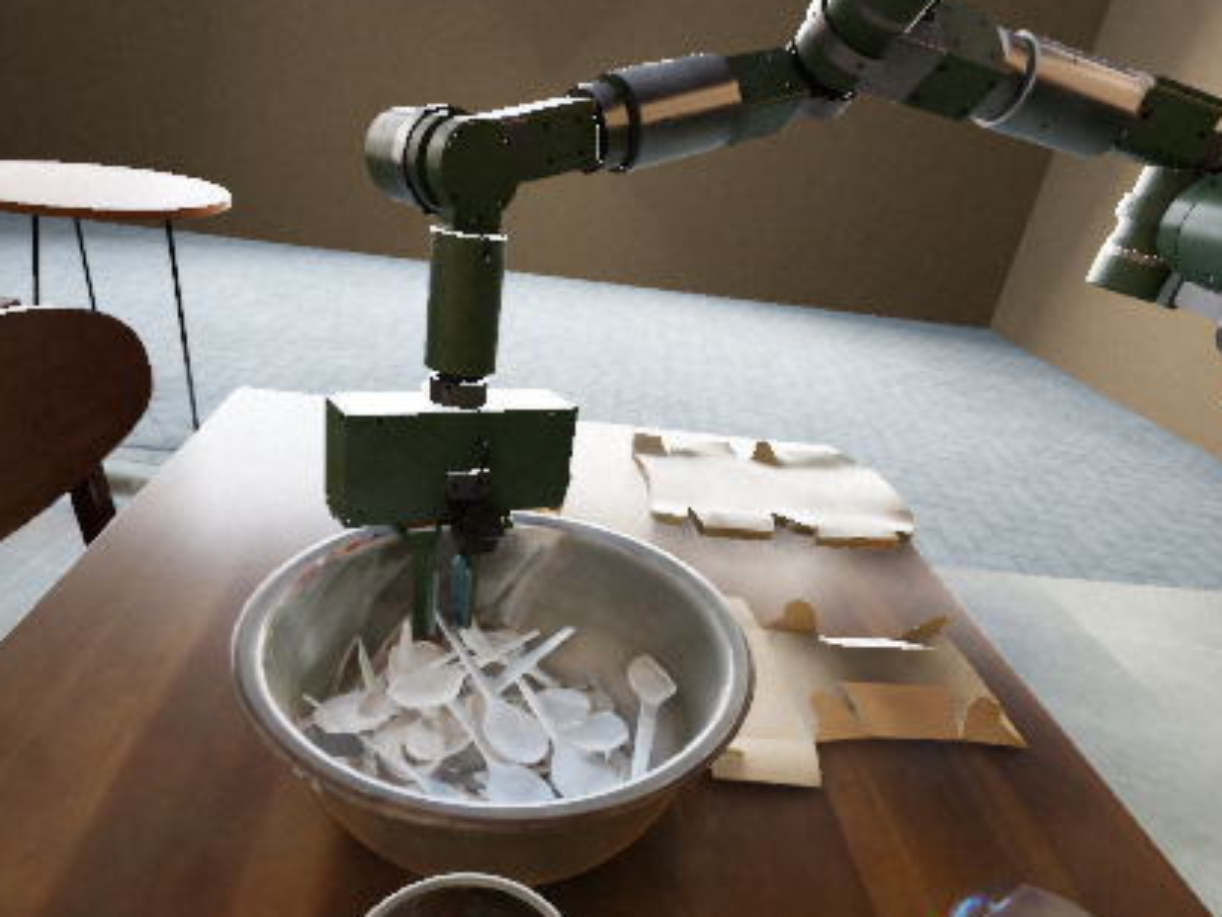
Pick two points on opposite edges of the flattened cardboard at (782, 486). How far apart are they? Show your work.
Physical size: about 30.6 cm
Endpoints: (649, 475), (898, 497)
Size in the image = sqrt((898 - 649)^2 + (497 - 475)^2) = 250 px
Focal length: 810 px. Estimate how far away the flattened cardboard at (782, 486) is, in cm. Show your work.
Depth = focal length * physical size / size in the image = 810 * 30.6 / 250 = 99.1 cm
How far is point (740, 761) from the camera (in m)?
0.58
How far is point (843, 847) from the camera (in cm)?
53.0
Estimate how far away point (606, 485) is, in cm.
96.2
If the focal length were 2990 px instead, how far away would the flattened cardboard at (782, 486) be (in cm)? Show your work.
Depth = focal length * physical size / size in the image = 2990 * 30.6 / 250 = 366.0 cm
